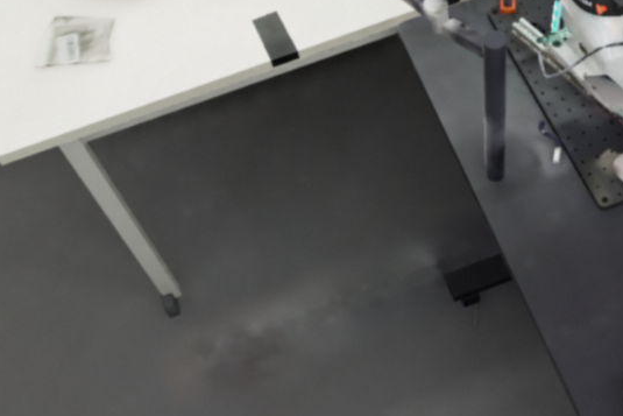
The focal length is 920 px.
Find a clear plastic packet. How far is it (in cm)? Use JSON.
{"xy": [52, 46], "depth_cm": 175.3}
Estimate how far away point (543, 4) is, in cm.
166.7
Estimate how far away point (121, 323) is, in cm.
224.1
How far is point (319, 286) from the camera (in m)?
2.246
